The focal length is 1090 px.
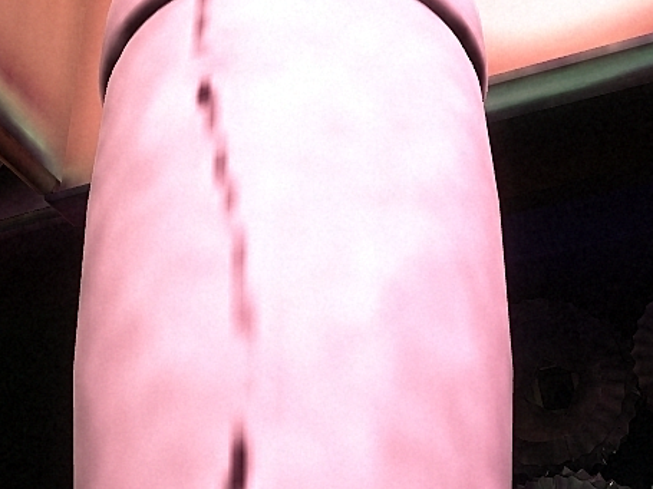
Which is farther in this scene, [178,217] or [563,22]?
[563,22]

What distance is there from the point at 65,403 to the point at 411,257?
108.0 cm

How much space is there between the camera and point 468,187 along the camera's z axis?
0.375 ft

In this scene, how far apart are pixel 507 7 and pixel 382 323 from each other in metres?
0.118

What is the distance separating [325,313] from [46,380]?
3.647 feet

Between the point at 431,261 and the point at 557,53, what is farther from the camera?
the point at 557,53

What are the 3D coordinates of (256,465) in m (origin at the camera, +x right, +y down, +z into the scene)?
(-0.006, 0.018, 0.089)

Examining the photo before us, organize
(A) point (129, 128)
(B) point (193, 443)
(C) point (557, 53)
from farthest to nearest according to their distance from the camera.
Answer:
(C) point (557, 53)
(A) point (129, 128)
(B) point (193, 443)

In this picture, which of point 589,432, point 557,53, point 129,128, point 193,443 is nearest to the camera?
point 193,443

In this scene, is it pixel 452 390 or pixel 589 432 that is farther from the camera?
pixel 589 432

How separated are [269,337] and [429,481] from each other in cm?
1.8

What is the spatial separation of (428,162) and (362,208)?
0.011 m

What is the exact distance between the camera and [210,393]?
0.305 feet

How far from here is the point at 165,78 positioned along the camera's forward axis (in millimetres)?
117

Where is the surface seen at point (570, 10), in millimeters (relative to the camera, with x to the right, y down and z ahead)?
(43, -41, 194)

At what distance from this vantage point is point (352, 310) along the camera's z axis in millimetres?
97

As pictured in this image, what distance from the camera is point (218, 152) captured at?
0.351ft

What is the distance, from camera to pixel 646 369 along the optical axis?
1.288ft

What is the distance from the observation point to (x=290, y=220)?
10.2 centimetres

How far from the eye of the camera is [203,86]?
0.371 ft

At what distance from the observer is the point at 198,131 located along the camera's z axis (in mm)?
110

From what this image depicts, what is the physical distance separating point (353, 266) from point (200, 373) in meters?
0.017

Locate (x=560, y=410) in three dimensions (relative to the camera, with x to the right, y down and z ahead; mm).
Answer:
(94, 67, 440)
